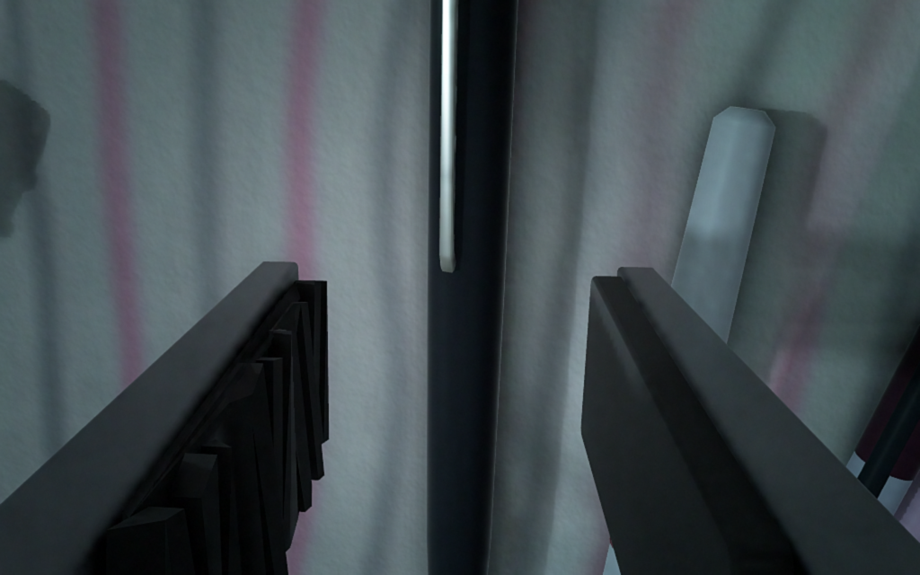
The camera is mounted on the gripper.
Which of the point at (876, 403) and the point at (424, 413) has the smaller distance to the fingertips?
Should be the point at (424, 413).
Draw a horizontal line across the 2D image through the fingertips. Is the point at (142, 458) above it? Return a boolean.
False.
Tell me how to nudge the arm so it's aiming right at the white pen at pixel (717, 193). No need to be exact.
4 cm to the right and 1 cm up, roughly.
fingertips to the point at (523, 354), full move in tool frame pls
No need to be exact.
Using the gripper's own axes, the move from the fingertips to the point at (523, 354) is 1 cm to the right, 2 cm down and 5 cm forward.
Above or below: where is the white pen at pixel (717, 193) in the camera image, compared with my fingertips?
The white pen at pixel (717, 193) appears above the fingertips in the camera image.
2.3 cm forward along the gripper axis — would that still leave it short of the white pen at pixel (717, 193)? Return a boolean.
true
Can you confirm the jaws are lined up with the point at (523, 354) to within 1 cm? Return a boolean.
false
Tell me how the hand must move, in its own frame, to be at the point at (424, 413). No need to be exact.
In the end effector's own frame, reaching the point at (424, 413) takes a move of 1 cm to the left, 3 cm down and 5 cm forward.
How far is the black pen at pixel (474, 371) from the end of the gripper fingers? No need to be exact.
The black pen at pixel (474, 371) is 4 cm away.
